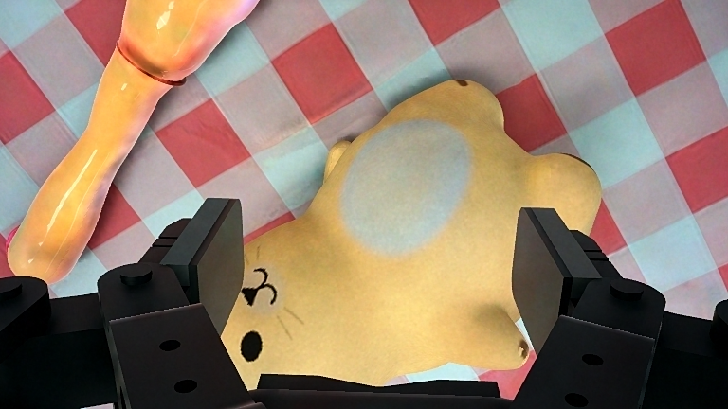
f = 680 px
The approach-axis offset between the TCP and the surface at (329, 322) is 10.6 centimeters.
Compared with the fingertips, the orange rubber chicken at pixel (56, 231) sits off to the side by 17.7 centimeters left.
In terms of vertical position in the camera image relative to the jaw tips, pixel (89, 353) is further down.
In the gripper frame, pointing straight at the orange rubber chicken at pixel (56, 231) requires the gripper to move down.
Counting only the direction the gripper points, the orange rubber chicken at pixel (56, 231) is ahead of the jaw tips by 20.0 centimeters.
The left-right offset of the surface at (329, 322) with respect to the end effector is 2.0 centimeters left.
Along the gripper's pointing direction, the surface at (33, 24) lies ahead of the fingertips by 23.6 centimeters.
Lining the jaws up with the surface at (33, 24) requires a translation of 18.9 centimeters left and 2.4 centimeters up.
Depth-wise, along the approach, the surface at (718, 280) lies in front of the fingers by 23.2 centimeters.
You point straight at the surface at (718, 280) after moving 20.5 centimeters right and 12.5 centimeters down.
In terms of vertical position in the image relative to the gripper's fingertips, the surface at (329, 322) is further down.
